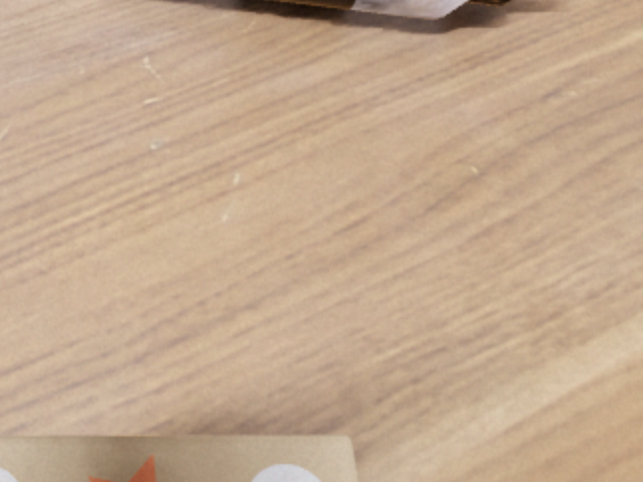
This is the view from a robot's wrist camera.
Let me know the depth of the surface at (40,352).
18.6 centimetres

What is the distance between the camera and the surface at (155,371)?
19.3 centimetres

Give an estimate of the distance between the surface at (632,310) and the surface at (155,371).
16.1 centimetres

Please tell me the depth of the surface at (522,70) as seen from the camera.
30.3 centimetres

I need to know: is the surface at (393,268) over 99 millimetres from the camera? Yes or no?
yes

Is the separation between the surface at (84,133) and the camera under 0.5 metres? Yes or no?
yes

